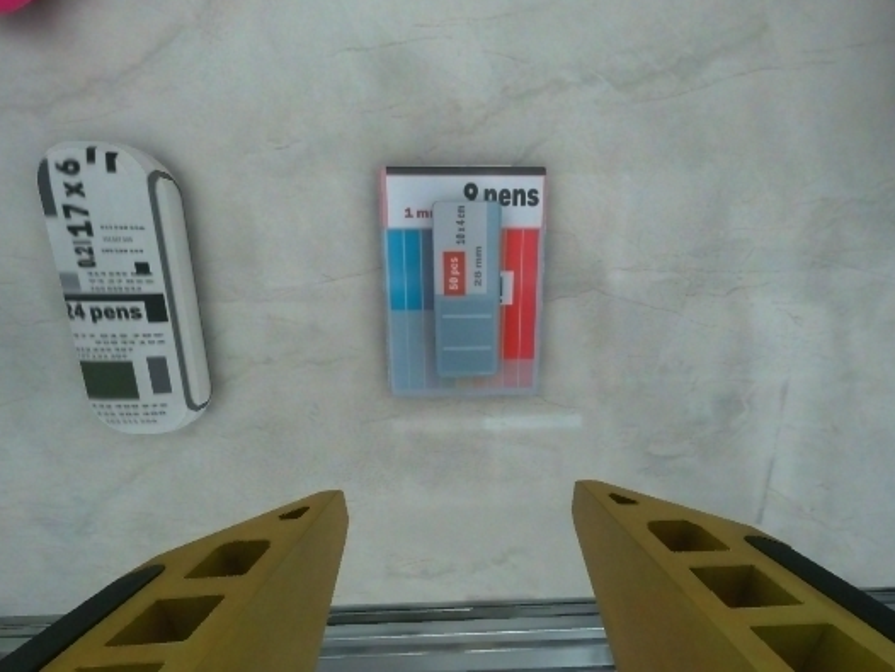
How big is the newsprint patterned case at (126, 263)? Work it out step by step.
Actual span ≈ 15.9 cm
Edges: (97, 141), (166, 431)
Apparent span = √((166 − 97)² + (431 − 141)²) = 298 px
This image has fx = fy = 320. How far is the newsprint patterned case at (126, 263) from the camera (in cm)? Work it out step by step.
Distance = focal length × actual span / apparent span = 320 × 15.9 / 298 = 17.1 cm
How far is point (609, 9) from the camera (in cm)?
17.9
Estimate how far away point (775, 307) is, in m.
0.215
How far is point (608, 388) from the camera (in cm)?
22.4
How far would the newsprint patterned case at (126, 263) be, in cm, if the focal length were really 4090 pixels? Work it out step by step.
Distance = focal length × actual span / apparent span = 4090 × 15.9 / 298 = 218.2 cm
